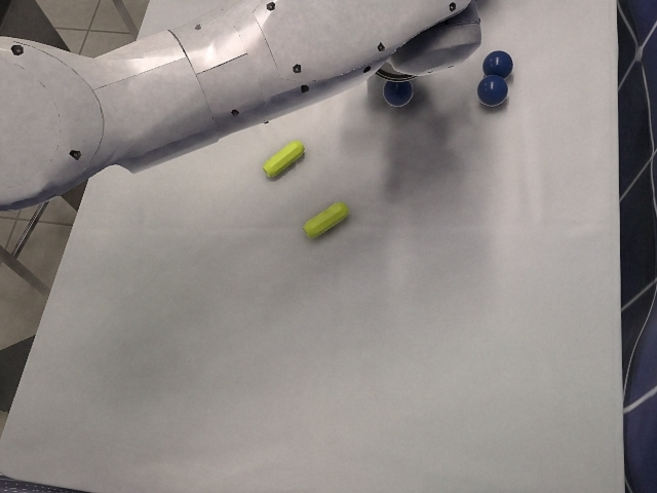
Is the stool @ <42, 289> nearer the camera than the yellow-green stick @ <335, 216> is? (yes/no)

no

Of the dark blue ball @ <496, 62> and the surface at <224, 434>, which sits deeper in the scene?

the dark blue ball @ <496, 62>

How far into the scene is the surface at <505, 438>, counting from the camera?

579 millimeters

How far is the surface at <344, 348> from where the picture was taken?

626 millimeters

Depth reading at the surface at <555, 406>?

586 millimeters

What's the camera depth reading for the surface at <439, 181>?

689 millimeters

Depth difference? the surface at <528, 175> vs. the surface at <229, 103>.

268 millimeters

